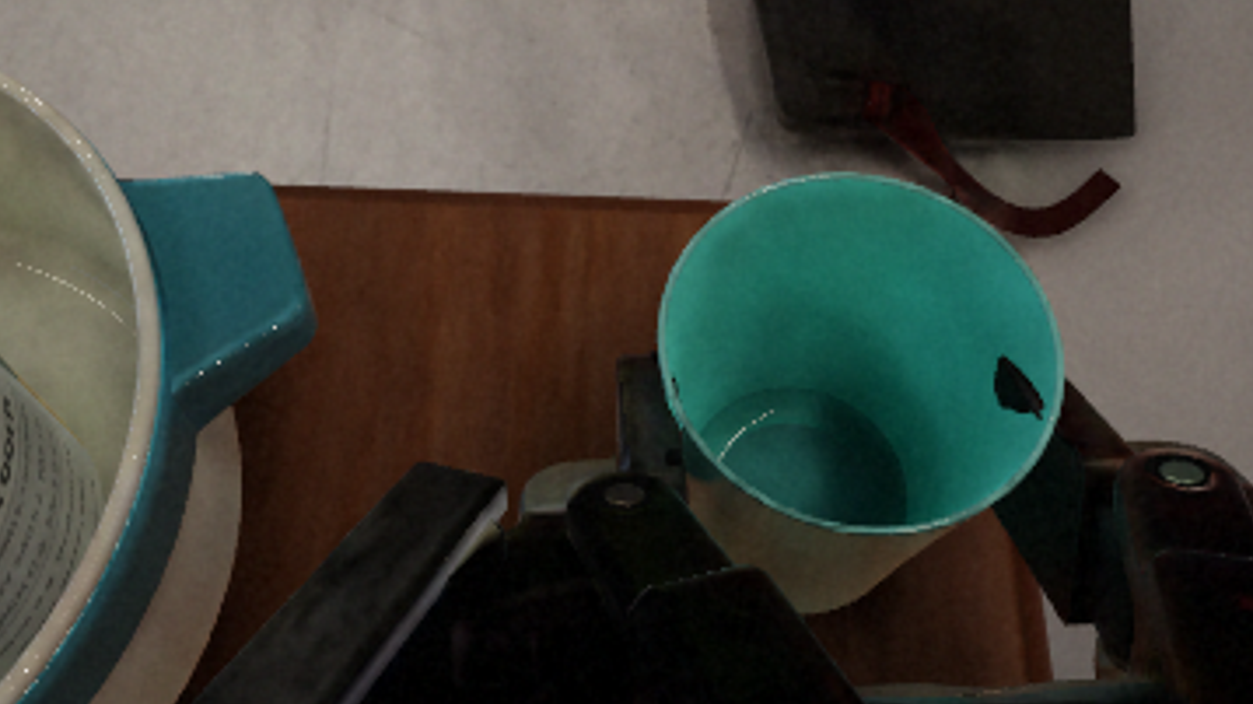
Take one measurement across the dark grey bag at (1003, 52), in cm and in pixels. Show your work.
Real span ≈ 33.9 cm
Edges: (773, 86), (1133, 34)
Span in the image = √((1133 − 773)² + (86 − 34)²) = 364 px
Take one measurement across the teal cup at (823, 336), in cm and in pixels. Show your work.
Real span ≈ 4.9 cm
Edges: (730, 203), (955, 525)
Span in the image = √((955 − 730)² + (525 − 203)²) = 393 px
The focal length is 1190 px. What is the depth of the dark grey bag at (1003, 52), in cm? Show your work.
Distance = focal length × real span ÷ span in the image = 1190 × 33.9 ÷ 364 = 110.8 cm
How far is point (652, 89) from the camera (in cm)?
118.3
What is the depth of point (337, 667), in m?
0.094
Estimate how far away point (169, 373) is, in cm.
15.7
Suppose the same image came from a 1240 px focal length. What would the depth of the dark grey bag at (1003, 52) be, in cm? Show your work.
Distance = focal length × real span ÷ span in the image = 1240 × 33.9 ÷ 364 = 115.5 cm
